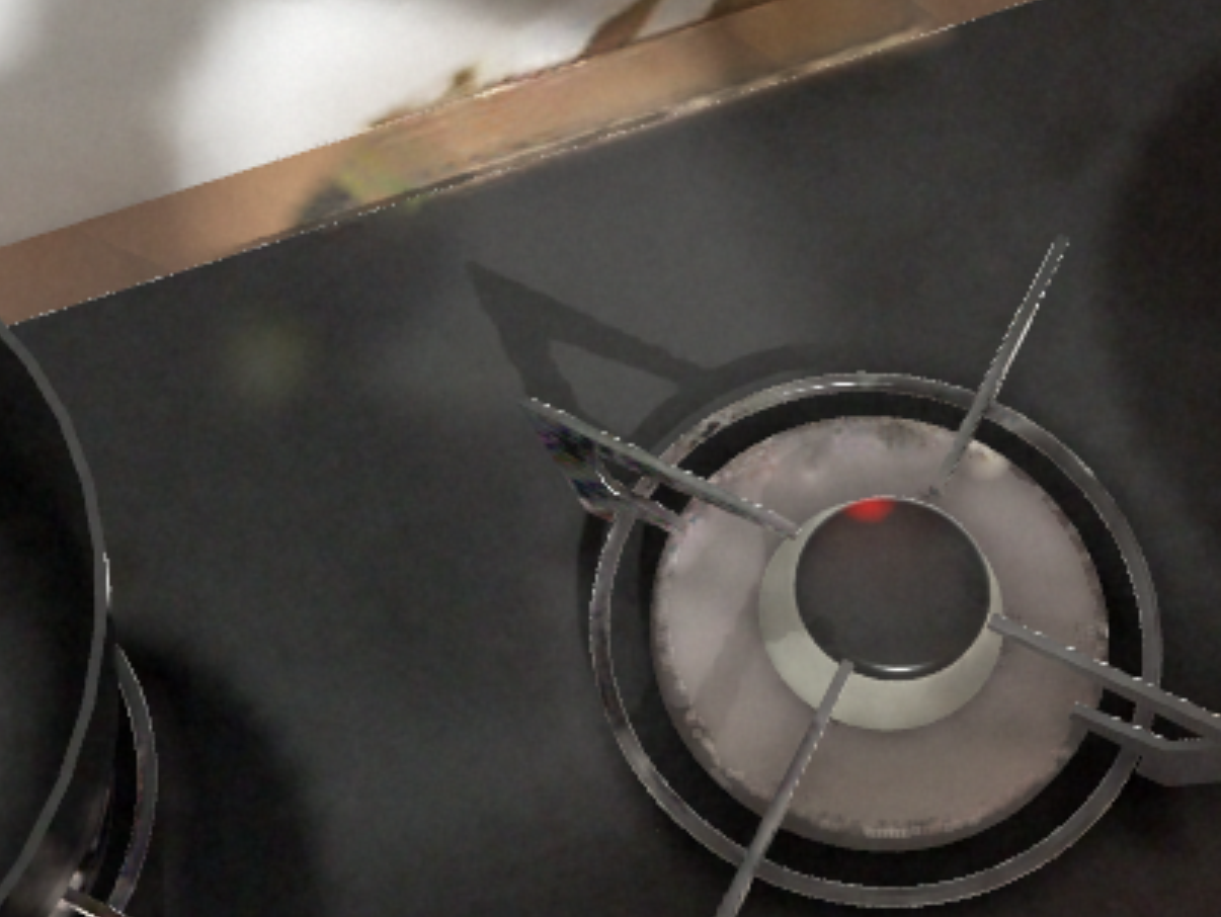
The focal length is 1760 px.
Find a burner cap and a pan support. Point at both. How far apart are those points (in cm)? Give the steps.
Burner cap: pixel (921, 590), depth ≈ 42.7 cm
Pan support: pixel (584, 441), depth ≈ 43.9 cm
Difference across the image ≈ 8.9 cm
Depth difference = 43.9 - 42.7 = 1.2 cm
Total distance = sqrt(difference across the image^2 + depth difference^2) = sqrt(8.9^2 + 1.2^2) = 9.0 cm
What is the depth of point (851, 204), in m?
0.512
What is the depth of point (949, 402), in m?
0.475
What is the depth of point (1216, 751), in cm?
41.1
